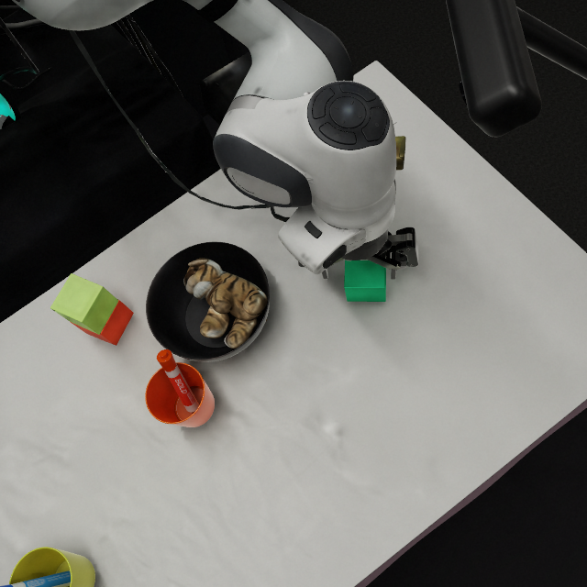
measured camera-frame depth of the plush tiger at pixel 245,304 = 32 inches.
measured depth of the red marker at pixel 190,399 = 32 inches.
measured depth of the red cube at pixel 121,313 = 35 inches.
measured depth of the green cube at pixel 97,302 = 33 inches.
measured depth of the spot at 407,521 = 30 inches.
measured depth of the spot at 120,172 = 38 inches.
